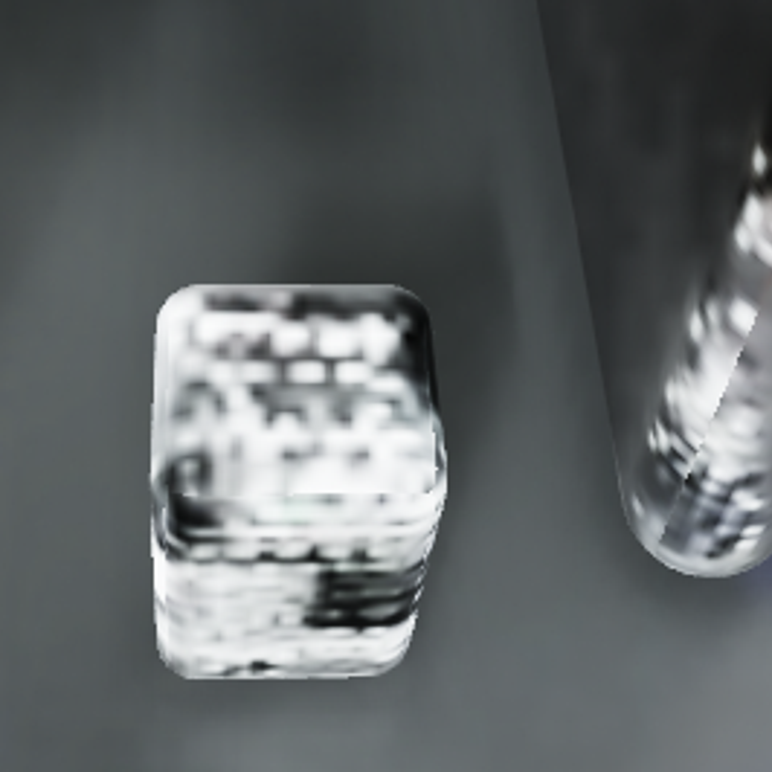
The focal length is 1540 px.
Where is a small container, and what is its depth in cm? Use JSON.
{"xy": [253, 471], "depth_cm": 18.6}
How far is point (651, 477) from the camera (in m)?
0.22
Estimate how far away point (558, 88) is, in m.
0.28
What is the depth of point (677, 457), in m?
0.21
